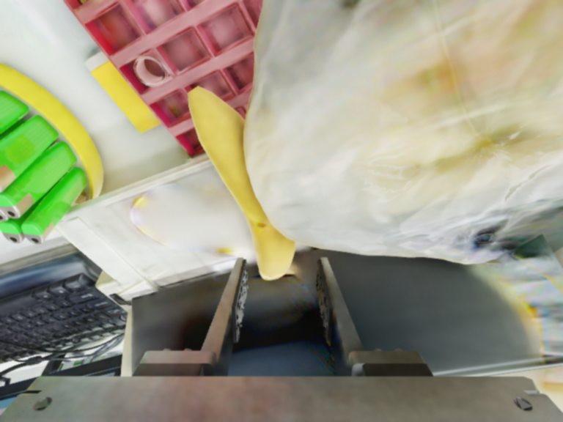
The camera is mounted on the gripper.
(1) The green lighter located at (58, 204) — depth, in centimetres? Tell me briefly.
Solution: 22.6 cm or so.
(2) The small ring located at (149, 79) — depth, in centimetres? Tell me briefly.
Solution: 20.7 cm or so.
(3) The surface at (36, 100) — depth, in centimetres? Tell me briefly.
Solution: 22.1 cm or so.
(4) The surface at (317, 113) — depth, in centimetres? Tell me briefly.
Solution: 13.8 cm or so.
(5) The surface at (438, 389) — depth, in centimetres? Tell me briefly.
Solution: 9.9 cm or so.
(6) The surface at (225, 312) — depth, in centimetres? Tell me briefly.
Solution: 15.1 cm or so.
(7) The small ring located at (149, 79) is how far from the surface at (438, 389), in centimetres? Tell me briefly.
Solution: 22.6 cm
